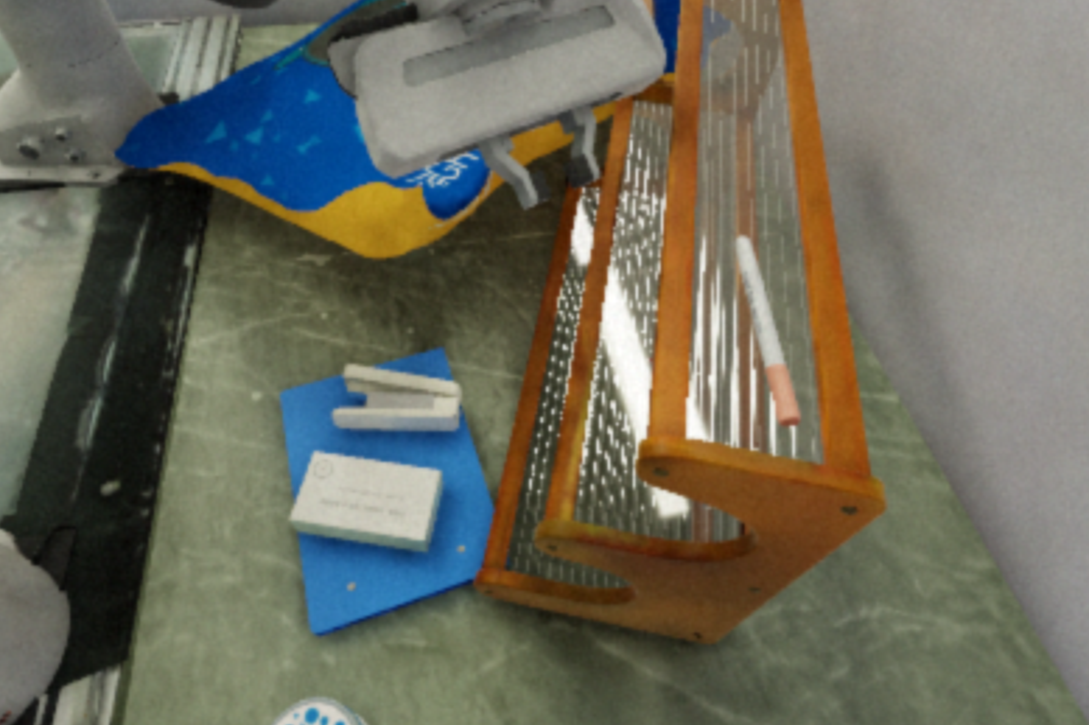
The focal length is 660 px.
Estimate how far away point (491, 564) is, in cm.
53.1
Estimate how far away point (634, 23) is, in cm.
42.5
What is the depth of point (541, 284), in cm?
74.8
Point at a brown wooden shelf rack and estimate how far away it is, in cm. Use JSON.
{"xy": [594, 485], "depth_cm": 44.2}
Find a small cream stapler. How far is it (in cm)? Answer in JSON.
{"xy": [415, 396], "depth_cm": 60.6}
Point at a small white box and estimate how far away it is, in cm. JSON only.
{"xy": [359, 516], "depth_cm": 53.2}
